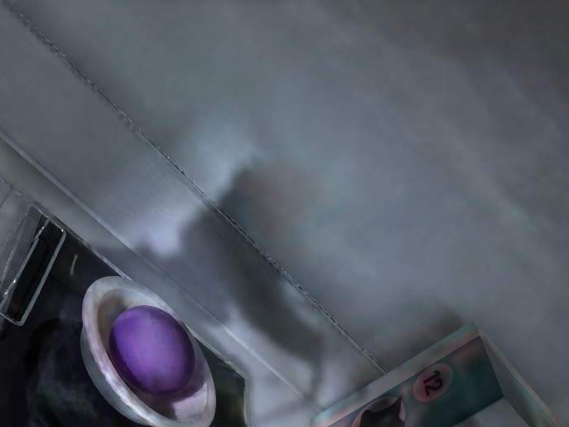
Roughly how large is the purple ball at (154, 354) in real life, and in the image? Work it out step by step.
Real span ≈ 8.3 cm
Endpoints: (117, 317), (186, 385)
Apparent span = √((186 − 117)² + (385 − 317)²) = 97 px
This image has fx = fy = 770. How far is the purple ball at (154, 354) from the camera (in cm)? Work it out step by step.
Depth = focal length × real span ÷ apparent span = 770 × 8.3 ÷ 97 = 65.9 cm
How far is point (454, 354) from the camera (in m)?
0.870
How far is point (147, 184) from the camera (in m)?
0.794
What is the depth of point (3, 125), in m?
0.745
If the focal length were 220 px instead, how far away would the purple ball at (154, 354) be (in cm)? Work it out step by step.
Depth = focal length × real span ÷ apparent span = 220 × 8.3 ÷ 97 = 18.8 cm
